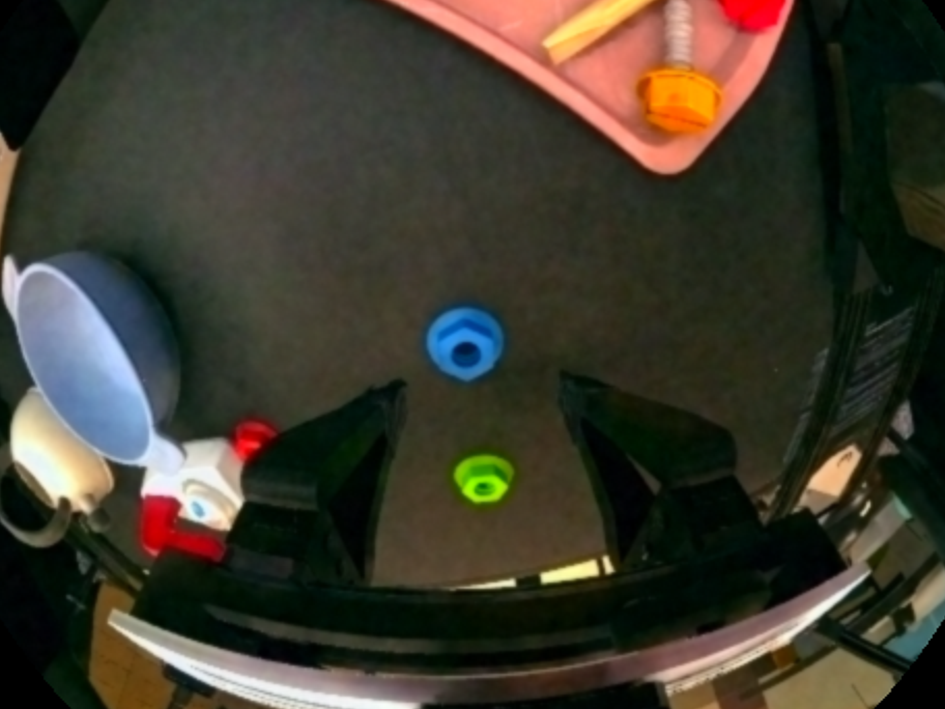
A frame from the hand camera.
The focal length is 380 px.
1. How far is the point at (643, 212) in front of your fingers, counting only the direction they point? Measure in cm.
3.4 cm
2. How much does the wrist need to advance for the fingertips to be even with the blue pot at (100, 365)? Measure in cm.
1.9 cm
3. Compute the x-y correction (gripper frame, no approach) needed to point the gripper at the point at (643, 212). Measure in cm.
right by 7.3 cm, then up by 6.3 cm
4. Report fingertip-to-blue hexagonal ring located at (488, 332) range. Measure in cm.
2.6 cm
